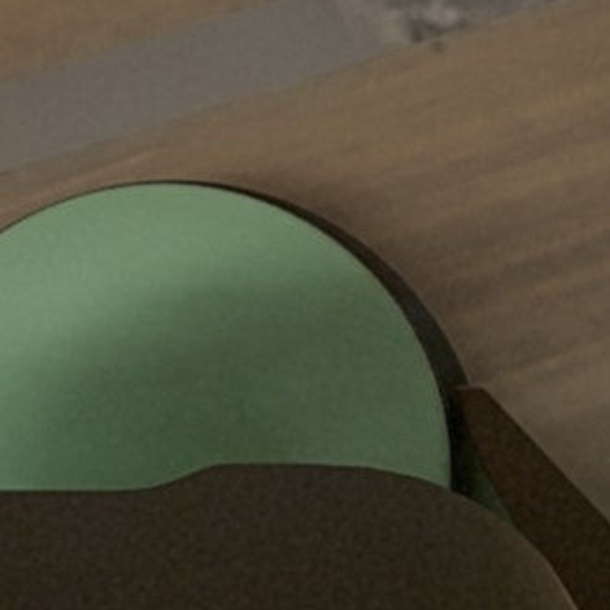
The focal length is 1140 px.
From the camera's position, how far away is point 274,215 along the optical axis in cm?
14.3

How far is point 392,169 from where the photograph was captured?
0.685 feet

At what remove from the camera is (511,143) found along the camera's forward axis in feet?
0.69

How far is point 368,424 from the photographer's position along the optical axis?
0.435 feet

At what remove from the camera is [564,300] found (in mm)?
204

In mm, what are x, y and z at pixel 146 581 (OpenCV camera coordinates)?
(-4, 8, 32)

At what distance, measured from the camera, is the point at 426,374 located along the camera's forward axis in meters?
0.14

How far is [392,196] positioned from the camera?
20.7 centimetres

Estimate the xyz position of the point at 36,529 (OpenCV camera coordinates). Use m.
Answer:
(-0.008, 0.007, 0.035)

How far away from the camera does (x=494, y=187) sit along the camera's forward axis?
8.22 inches

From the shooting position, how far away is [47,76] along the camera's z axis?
21.0 centimetres
